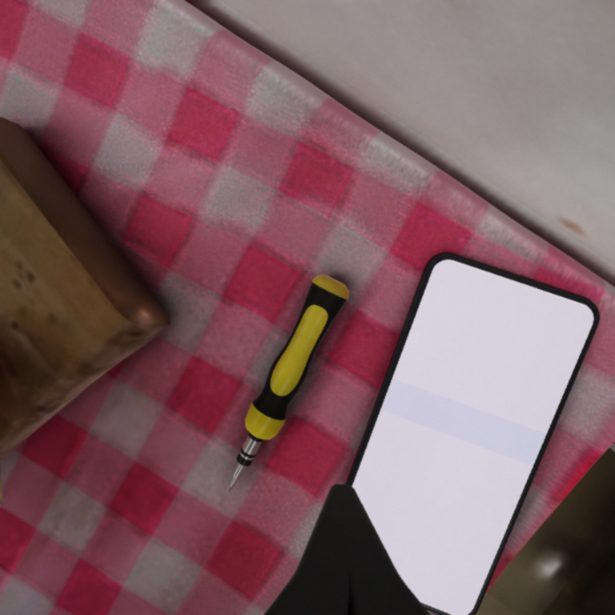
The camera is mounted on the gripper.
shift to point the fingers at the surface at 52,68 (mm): left 143, up 102
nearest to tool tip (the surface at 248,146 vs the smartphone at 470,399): smartphone at 470,399
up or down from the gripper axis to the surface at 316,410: down
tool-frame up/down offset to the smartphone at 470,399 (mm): down 39
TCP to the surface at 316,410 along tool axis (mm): 113
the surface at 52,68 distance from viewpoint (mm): 229
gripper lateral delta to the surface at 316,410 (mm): left 9
